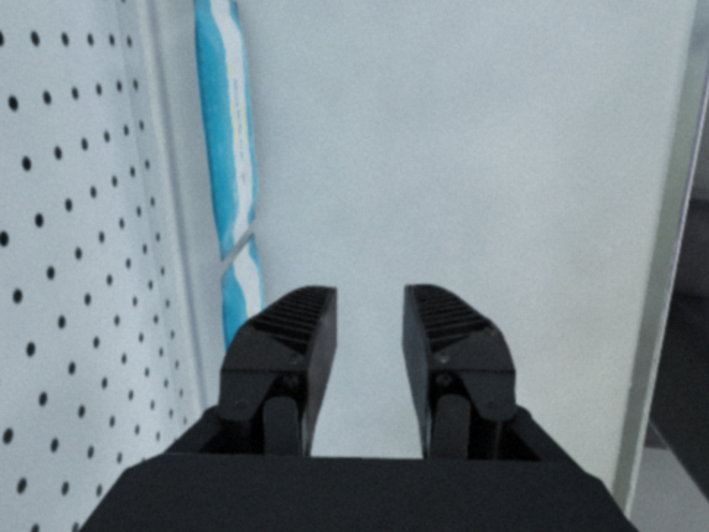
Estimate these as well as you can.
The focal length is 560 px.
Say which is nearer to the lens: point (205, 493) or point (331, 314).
point (205, 493)

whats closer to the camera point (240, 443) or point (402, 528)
point (402, 528)

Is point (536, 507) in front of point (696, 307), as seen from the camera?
yep

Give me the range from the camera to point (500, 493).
approximately 84 mm

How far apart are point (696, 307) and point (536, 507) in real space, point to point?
approximately 909 mm

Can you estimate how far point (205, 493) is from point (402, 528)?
approximately 29 mm

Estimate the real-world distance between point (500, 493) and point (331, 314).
approximately 108 mm

